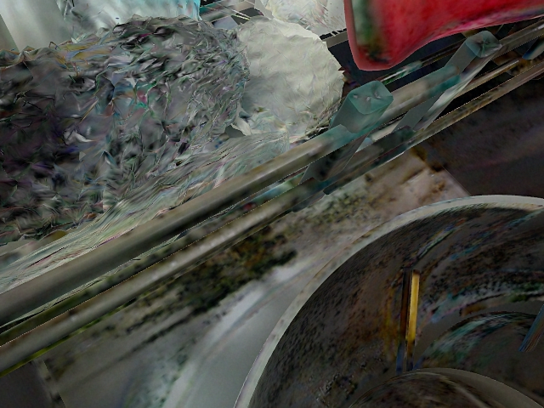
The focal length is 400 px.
Find the distance between the surface at (x=59, y=249) and the camera. In m, please. Roughly is fine.
0.11 metres
Say the depth of the surface at (x=430, y=231). In m, please. Roughly is fine.
0.23 metres
Which has the lower depth value, the surface at (x=446, y=396) or the surface at (x=147, y=126)?
the surface at (x=147, y=126)
